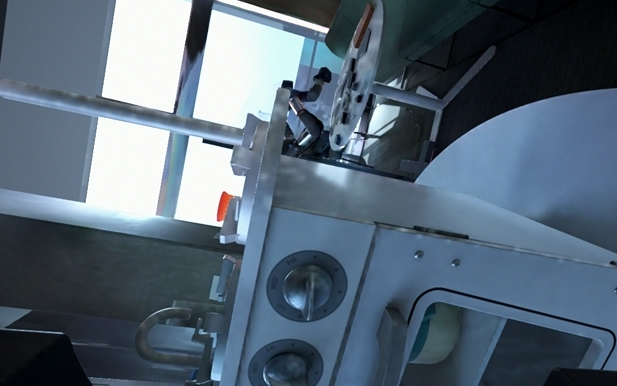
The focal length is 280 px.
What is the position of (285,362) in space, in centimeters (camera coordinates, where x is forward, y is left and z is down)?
(21.2, 1.8, 12.9)

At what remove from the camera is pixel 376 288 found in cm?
21.0

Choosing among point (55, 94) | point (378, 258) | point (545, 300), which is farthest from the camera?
point (55, 94)

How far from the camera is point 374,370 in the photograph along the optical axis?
0.752 ft

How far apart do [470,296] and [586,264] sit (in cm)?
10.0

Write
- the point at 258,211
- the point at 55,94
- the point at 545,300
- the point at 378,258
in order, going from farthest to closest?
the point at 55,94 > the point at 545,300 > the point at 378,258 > the point at 258,211

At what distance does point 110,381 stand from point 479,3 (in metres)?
1.979

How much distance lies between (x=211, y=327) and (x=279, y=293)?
0.115 meters

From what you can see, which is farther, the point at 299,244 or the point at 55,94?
the point at 55,94

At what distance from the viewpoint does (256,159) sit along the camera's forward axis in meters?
0.239

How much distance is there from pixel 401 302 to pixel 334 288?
0.055 m

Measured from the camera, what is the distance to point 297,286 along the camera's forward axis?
19.3 cm

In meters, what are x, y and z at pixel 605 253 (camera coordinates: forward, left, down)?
(0.284, -0.304, 0.062)

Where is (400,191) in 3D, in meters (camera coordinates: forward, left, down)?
(0.378, -0.125, -0.002)

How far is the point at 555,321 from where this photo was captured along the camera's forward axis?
0.779 feet

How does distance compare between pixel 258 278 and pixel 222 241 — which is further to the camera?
pixel 222 241

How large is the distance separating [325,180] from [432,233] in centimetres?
14.7

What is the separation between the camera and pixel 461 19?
1.514 metres

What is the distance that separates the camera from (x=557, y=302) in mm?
233

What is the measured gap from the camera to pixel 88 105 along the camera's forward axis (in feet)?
1.249

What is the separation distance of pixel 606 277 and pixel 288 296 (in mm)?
266

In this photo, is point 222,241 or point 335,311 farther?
point 222,241

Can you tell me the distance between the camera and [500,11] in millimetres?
1391
